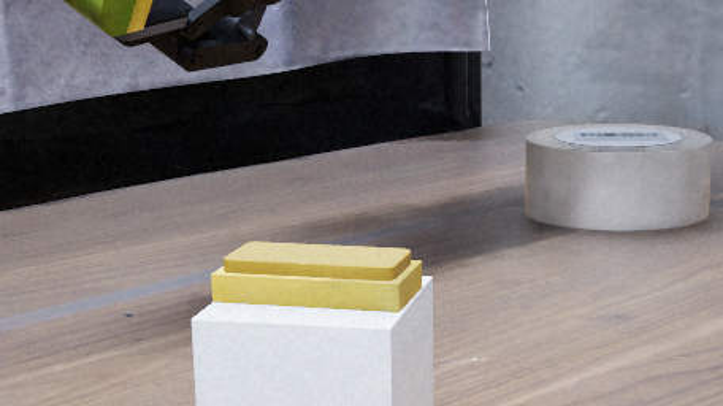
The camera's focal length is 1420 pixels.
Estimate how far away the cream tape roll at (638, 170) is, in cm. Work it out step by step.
True span ≈ 11.4 cm
Opposite edges: (525, 177), (709, 177)
Span in pixels = 709 − 525 = 184 px
Depth = focal length × true span ÷ span in pixels = 1420 × 11.4 ÷ 184 = 88.0 cm
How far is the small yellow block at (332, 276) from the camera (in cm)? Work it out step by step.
True span ≈ 6.9 cm
Opposite edges: (214, 271), (421, 281)
Span in pixels = √((421 − 214)² + (281 − 271)²) = 207 px
Depth = focal length × true span ÷ span in pixels = 1420 × 6.9 ÷ 207 = 47.3 cm
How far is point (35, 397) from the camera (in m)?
0.583
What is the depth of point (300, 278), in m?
0.461
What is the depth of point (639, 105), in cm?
126.0
